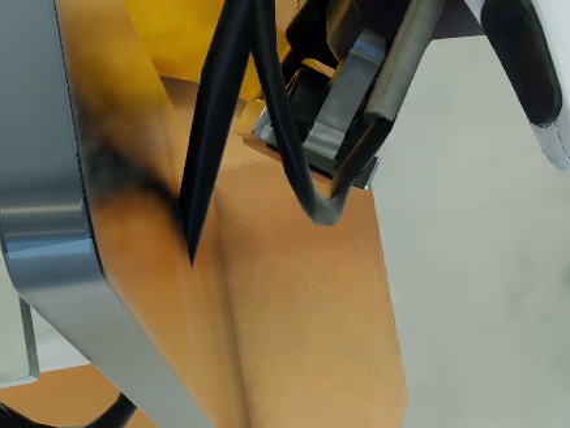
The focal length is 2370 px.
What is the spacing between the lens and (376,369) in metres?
0.735

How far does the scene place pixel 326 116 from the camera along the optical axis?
0.608 meters

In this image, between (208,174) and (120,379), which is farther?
(208,174)

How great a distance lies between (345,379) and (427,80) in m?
0.603

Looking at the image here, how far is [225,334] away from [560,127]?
0.451ft

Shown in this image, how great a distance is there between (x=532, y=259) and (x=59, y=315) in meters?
1.056

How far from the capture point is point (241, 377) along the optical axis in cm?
72.0

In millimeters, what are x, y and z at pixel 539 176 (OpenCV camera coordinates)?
(141, -21, 1313)

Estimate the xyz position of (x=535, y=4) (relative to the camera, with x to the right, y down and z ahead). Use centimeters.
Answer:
(5.4, -4.5, 50.8)

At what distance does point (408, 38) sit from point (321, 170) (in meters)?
0.076

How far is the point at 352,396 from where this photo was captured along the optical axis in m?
0.734

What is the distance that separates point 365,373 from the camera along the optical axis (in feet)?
2.410

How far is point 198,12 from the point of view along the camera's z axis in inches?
28.24

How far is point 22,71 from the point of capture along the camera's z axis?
0.236 meters

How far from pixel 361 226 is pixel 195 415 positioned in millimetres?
324

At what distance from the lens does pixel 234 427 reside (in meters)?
0.569

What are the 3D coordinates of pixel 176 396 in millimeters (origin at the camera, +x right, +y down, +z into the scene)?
(-17, 29, 379)

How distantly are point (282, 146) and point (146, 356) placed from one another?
14.3cm

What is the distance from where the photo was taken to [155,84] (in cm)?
44.8
